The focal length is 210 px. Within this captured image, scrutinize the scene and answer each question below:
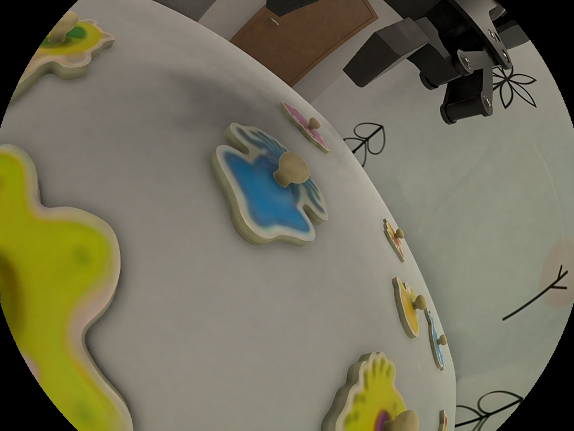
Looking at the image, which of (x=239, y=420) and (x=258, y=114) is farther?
(x=258, y=114)

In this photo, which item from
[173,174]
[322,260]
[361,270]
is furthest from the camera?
[361,270]

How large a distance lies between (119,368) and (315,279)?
58 millimetres

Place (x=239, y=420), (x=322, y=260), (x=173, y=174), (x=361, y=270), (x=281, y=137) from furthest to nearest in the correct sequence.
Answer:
(x=281, y=137)
(x=361, y=270)
(x=322, y=260)
(x=173, y=174)
(x=239, y=420)

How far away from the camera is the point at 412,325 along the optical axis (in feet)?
0.342

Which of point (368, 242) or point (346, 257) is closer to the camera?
point (346, 257)

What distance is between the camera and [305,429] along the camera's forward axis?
0.092ft

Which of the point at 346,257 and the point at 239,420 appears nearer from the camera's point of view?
the point at 239,420

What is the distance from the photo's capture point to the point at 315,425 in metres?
0.030

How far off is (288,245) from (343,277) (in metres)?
0.031

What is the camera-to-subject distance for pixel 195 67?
0.292 feet

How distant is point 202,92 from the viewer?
7.8 cm

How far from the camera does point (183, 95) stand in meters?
0.065

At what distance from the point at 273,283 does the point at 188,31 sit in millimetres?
229

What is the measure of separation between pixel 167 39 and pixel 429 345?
1.044 feet

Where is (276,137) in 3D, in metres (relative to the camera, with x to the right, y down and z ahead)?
(-0.006, -0.044, 0.112)

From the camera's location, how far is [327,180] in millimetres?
138

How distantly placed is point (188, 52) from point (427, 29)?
0.134 metres

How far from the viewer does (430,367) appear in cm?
10.8

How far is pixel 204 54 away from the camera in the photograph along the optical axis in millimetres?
114

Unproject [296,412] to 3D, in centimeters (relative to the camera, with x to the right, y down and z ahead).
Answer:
(0.2, 4.3, 3.0)

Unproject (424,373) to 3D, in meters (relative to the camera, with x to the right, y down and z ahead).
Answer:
(0.096, 0.110, 0.091)

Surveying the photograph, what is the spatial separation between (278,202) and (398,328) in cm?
10.1
